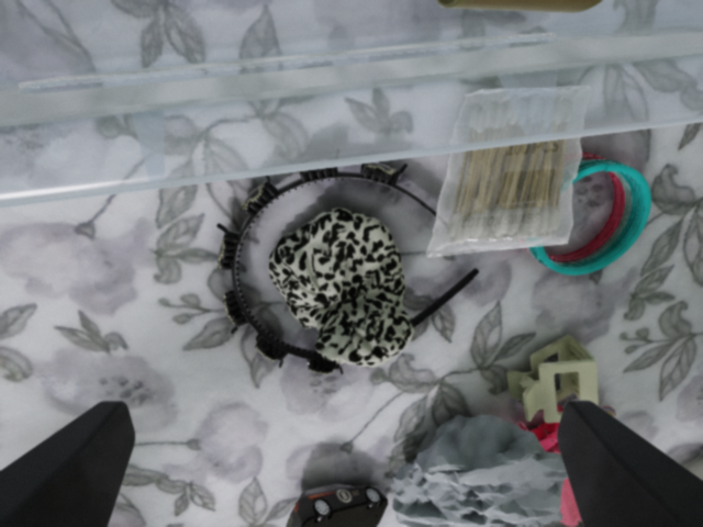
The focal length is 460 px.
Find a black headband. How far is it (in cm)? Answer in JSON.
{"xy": [264, 337], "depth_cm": 25.9}
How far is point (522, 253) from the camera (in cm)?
28.2
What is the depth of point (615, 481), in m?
0.069
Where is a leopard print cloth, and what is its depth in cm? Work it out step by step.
Location: (312, 265)
Opposite edges: (309, 221), (391, 358)
Size in pixels = √((391 - 309)² + (358 - 221)²) = 160 px
Real size ≈ 8.1 cm
Distance = focal length × real size / size in pixels = 460 × 8.1 / 160 = 23.3 cm
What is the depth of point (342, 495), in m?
0.314
